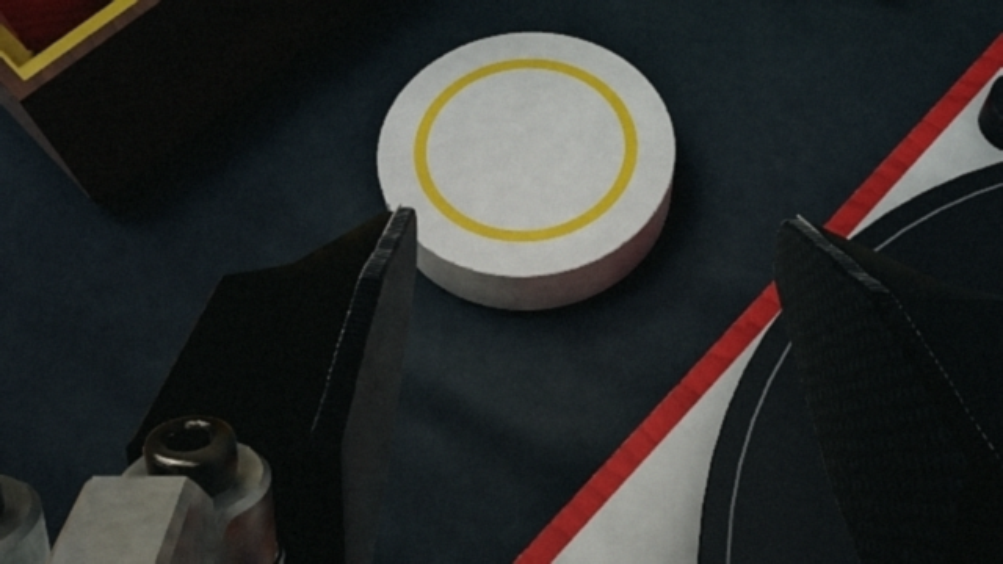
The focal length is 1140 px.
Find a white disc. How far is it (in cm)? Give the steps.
Location: (489, 141)
Edge pixels: (378, 171), (673, 171)
Size in pixels = 673 − 378 = 295 px
True size ≈ 7.0 cm
Distance = focal length × true size ÷ size in pixels = 1140 × 7.0 ÷ 295 = 27.1 cm
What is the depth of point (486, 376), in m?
0.27
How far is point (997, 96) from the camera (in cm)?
23.0
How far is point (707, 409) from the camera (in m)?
0.21
